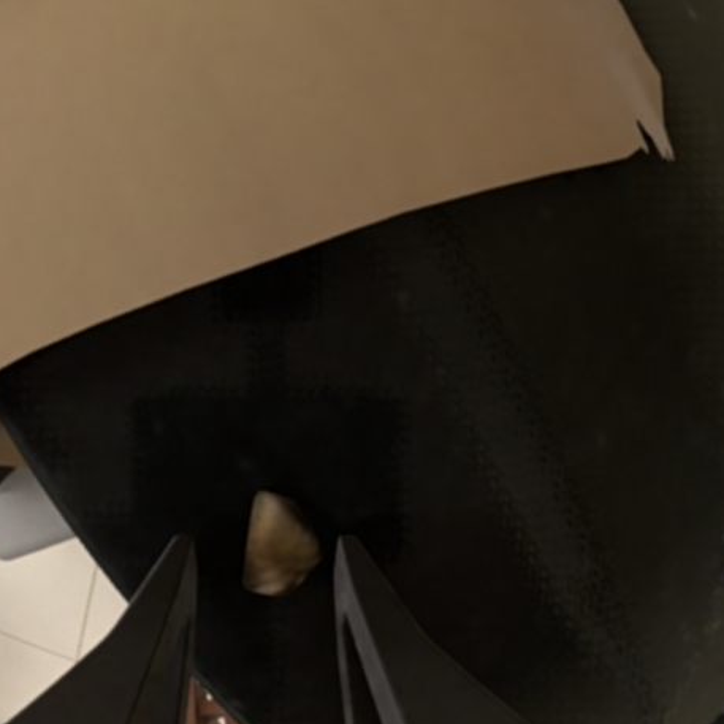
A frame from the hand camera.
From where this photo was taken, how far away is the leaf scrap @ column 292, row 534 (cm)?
Estimated at 11.0 cm.
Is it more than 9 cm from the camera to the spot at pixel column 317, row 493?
yes
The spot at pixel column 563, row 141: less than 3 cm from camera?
no
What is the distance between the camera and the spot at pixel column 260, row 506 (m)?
The spot at pixel column 260, row 506 sits about 0.109 m away.
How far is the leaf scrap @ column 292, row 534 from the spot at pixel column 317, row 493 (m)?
My estimate is 0.010 m.
